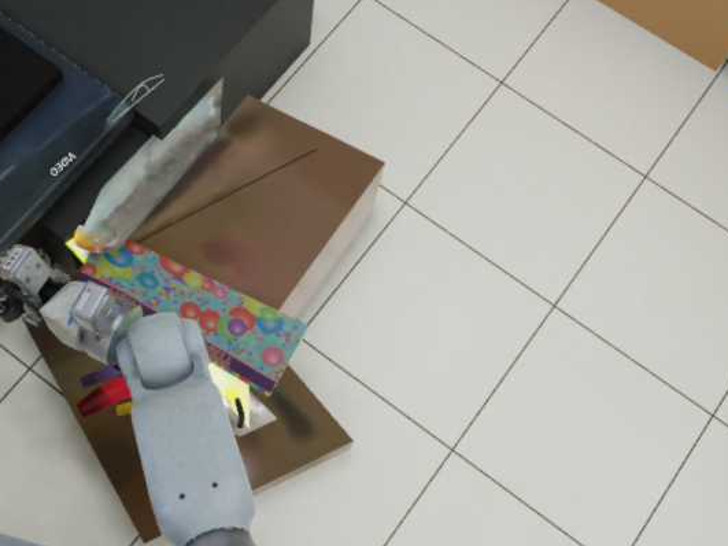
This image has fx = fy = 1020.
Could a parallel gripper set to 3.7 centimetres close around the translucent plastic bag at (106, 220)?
nope
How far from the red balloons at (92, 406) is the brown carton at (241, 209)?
36 centimetres
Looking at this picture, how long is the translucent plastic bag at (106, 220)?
33 centimetres
